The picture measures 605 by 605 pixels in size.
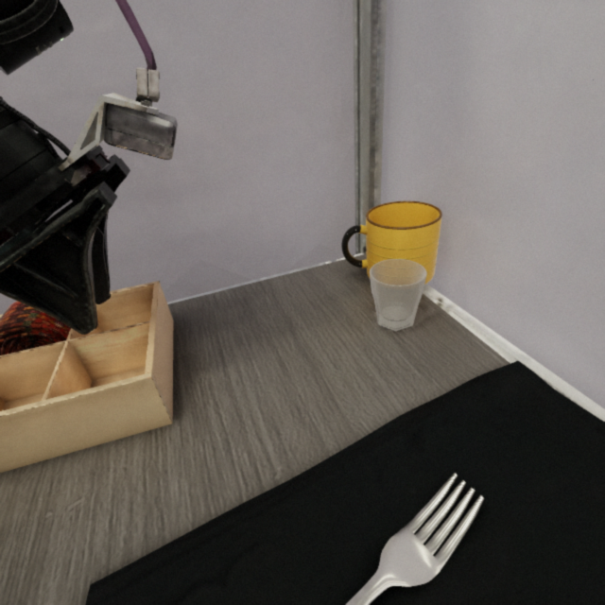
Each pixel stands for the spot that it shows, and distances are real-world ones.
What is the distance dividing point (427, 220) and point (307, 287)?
0.174 meters

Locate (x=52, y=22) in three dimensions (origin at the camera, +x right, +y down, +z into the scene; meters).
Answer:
(-0.155, -0.174, 0.228)

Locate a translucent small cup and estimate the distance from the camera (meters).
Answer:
[397,302], 0.360 meters

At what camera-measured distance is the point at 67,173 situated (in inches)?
9.02

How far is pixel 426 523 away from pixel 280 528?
0.091 metres

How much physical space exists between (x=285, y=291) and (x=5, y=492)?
32.5 centimetres

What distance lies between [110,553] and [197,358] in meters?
0.181

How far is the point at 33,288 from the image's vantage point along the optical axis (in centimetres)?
26.6

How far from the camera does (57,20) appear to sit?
0.752ft

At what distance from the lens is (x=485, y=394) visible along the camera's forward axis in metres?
0.302

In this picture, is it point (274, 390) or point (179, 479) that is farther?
point (274, 390)

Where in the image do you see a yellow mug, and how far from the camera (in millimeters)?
(399, 233), 407 millimeters

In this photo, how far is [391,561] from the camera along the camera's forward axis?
0.669 feet

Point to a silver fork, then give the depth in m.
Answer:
(413,557), 0.209 m

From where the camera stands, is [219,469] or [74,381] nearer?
[219,469]

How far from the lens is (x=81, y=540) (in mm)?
242

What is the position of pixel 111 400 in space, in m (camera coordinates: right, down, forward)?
(-0.148, 0.075, 0.283)

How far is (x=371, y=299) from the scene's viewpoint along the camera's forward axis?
1.458 ft

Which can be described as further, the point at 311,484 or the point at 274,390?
the point at 274,390

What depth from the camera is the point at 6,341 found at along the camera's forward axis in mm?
331
